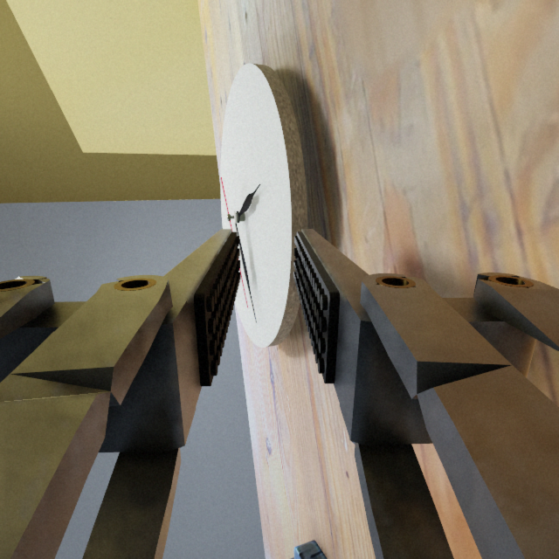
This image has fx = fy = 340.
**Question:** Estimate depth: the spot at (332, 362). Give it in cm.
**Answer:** Roughly 6.8 cm

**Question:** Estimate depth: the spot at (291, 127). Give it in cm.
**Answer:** Roughly 17.3 cm

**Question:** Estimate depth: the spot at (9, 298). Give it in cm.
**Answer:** Roughly 4.5 cm

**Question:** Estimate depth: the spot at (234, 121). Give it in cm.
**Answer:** Roughly 26.6 cm

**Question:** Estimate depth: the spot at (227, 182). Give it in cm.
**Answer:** Roughly 31.5 cm

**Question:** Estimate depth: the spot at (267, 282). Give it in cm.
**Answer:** Roughly 22.2 cm

